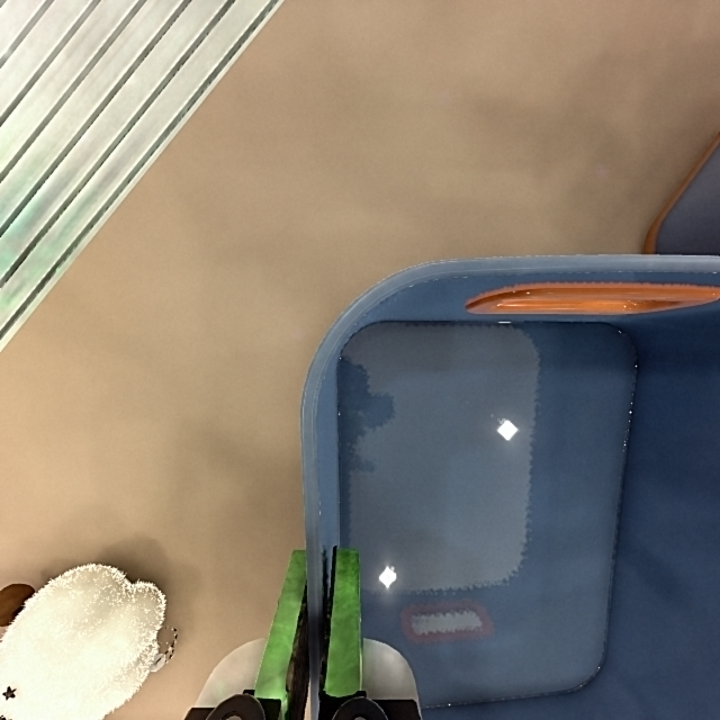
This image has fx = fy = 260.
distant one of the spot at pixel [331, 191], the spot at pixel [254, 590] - the spot at pixel [254, 590]
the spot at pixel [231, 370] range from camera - 16 centimeters
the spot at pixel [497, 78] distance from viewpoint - 15 centimeters
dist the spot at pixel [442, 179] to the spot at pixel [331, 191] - 7 centimeters
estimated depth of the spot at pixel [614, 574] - 17 centimeters
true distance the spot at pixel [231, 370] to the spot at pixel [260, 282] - 6 centimeters
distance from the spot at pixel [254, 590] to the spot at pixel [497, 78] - 35 centimeters
